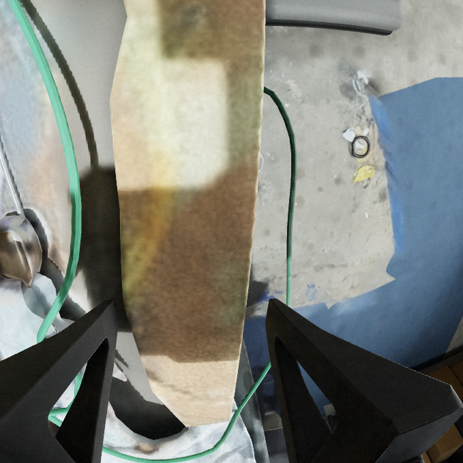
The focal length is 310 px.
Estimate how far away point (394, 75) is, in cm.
95.8
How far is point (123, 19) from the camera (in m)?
0.084
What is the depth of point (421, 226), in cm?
120.7
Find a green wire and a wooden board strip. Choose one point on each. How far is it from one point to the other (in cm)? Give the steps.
Green wire: pixel (41, 333), depth ≈ 10.0 cm
Wooden board strip: pixel (177, 305), depth ≈ 10.5 cm
Gap in the image plane ≈ 5.4 cm
Depth gap = 10.5 - 10.0 = 0.5 cm
Distance = sqrt(gap in the image plane^2 + depth gap^2) = sqrt(5.4^2 + 0.5^2) = 5.4 cm
